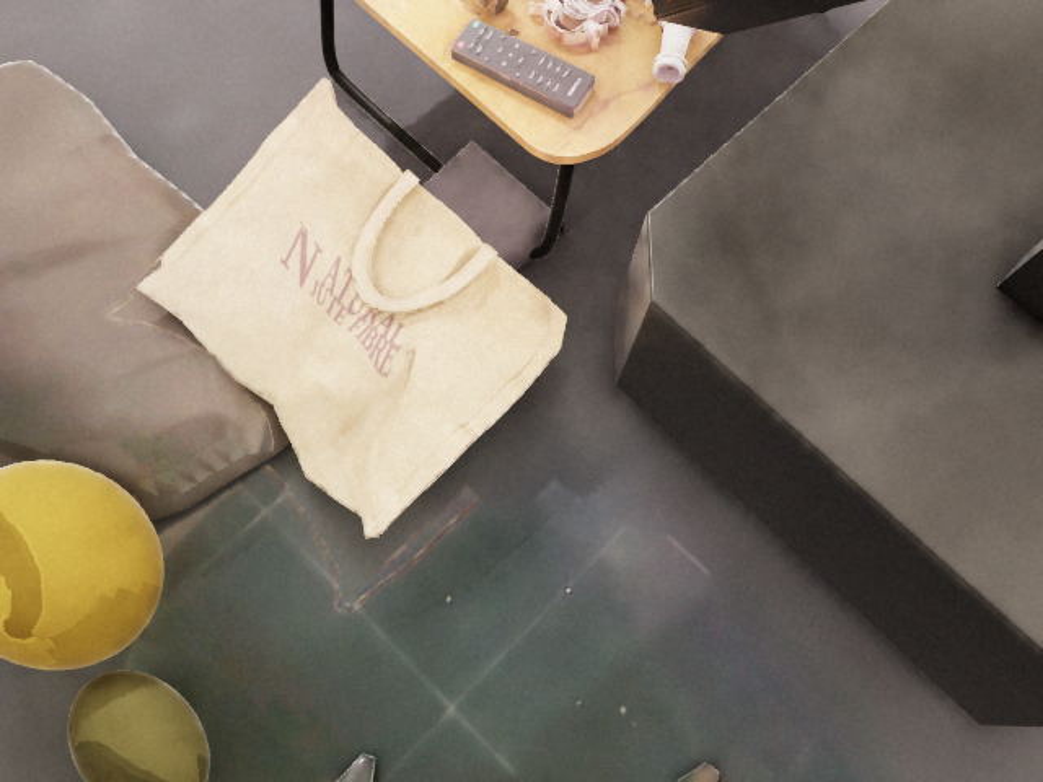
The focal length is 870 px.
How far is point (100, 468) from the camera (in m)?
0.824
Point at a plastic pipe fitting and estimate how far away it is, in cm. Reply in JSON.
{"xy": [680, 35], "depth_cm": 81.5}
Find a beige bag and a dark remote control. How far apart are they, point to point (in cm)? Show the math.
Beige bag: pixel (313, 281), depth ≈ 87.0 cm
Dark remote control: pixel (536, 83), depth ≈ 80.5 cm
Gap in the image plane ≈ 28.2 cm
Depth gap = 87.0 - 80.5 = 6.5 cm
Total distance = √(gap in the image plane² + depth gap²) = √(28.2² + 6.5²) = 28.9 cm
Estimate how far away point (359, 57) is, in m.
1.120
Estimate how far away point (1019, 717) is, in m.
0.764
